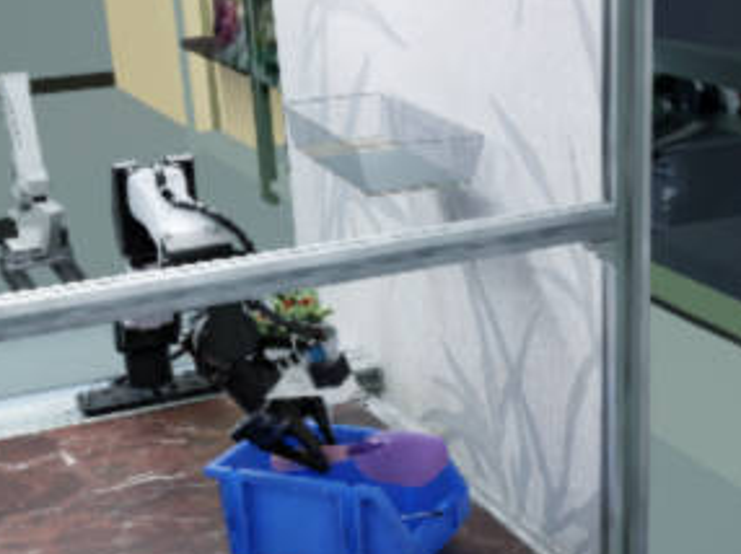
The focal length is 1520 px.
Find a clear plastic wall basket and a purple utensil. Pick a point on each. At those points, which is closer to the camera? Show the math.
Clear plastic wall basket: pixel (384, 133), depth ~ 196.5 cm
Purple utensil: pixel (382, 456), depth ~ 157.9 cm
Compare the depths: 157.9 < 196.5
Closer to the camera: purple utensil
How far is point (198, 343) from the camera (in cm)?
147.5
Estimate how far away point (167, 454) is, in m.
1.915
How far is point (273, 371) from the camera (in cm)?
158.7
